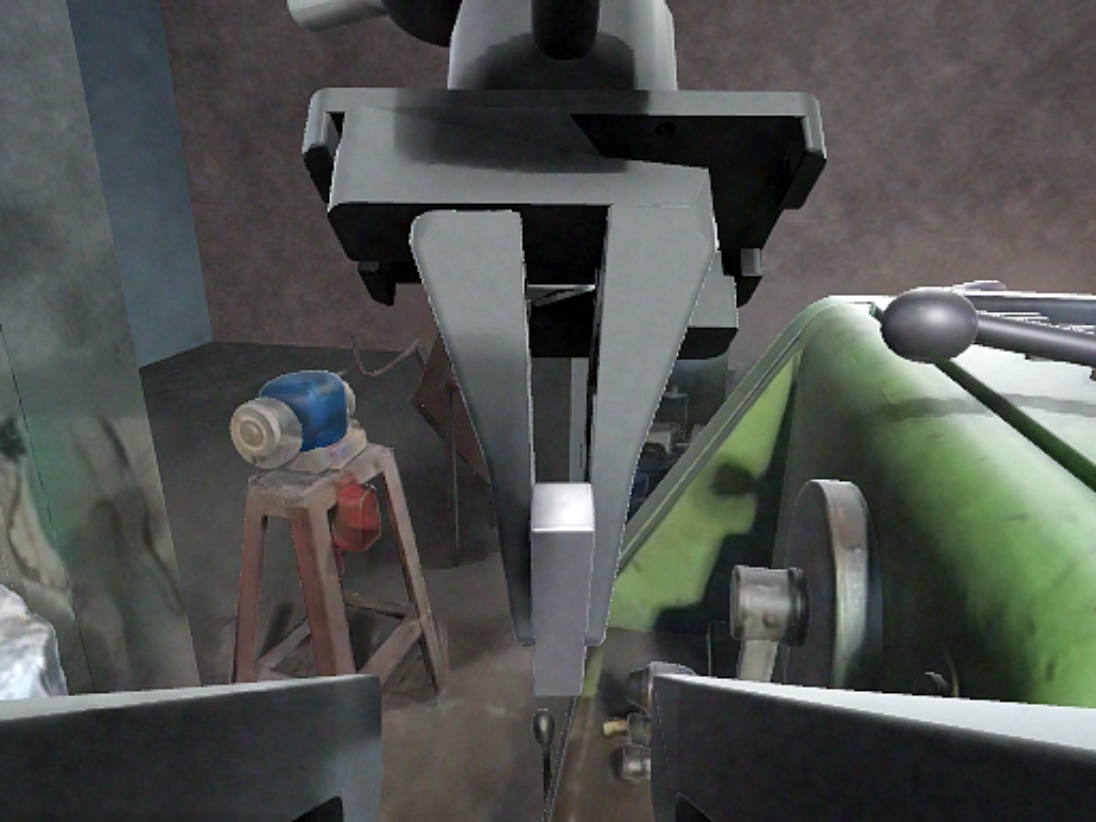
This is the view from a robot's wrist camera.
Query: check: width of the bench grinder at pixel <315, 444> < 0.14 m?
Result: No.
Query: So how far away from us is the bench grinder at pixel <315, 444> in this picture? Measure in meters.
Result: Roughly 1.331 m.
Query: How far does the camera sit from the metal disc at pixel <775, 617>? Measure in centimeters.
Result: Roughly 43.5 cm.
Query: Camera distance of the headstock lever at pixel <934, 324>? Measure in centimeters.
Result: Roughly 29.7 cm.
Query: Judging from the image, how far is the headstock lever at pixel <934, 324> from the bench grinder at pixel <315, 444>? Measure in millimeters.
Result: Roughly 1206 mm.
